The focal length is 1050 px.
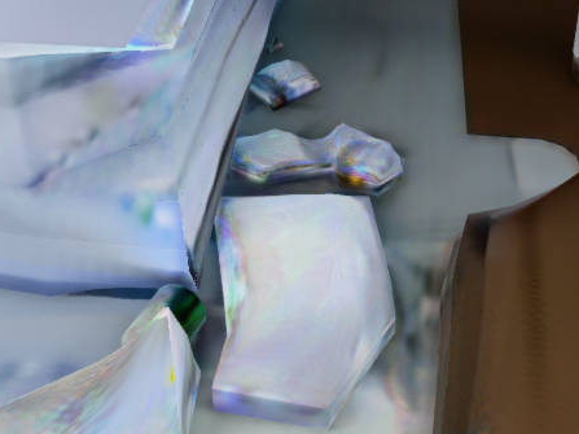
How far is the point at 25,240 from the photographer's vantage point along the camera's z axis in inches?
27.94

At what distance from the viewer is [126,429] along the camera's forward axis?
0.599 meters

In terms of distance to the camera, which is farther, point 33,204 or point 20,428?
point 33,204

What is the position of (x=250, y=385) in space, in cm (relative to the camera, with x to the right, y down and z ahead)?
(-2.4, 10.3, 64.2)

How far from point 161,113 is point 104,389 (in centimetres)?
19.9

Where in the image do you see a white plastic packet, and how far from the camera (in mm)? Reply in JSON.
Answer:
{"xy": [117, 404], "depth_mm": 604}

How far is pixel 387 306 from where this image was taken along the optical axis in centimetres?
70.1

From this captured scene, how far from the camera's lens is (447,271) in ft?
2.447

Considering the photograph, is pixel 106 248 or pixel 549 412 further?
pixel 106 248

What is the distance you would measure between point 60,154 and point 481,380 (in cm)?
30.1

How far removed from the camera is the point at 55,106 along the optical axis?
0.656 metres

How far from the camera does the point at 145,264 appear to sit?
696 mm

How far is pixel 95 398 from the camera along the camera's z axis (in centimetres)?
61.1

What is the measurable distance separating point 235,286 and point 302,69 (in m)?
0.304

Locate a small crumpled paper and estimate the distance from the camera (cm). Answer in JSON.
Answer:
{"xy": [281, 79], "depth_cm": 93.6}

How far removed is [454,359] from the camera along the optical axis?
0.643 metres

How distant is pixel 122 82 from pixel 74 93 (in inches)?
1.31

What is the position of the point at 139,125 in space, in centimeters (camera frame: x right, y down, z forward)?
(-10.2, -6.2, 70.3)

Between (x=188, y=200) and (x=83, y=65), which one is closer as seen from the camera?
(x=83, y=65)
